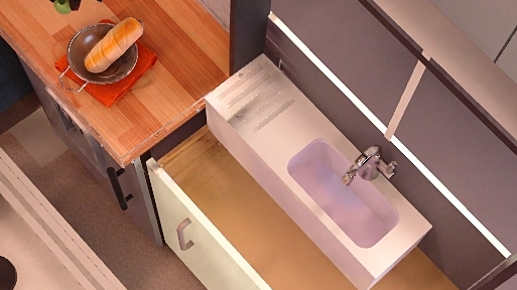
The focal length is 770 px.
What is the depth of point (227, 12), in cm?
108.3
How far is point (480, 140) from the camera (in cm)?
170.4
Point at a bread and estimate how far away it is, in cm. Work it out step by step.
Pixel: (112, 52)
Edge pixels: (88, 70), (137, 21)
Size in pixels = √((137 − 88)² + (70 − 21)²) = 69 px
Physical size ≈ 9.6 cm
Depth = focal length × physical size ÷ size in pixels = 770 × 9.6 ÷ 69 = 107.1 cm
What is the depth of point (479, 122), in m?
1.719
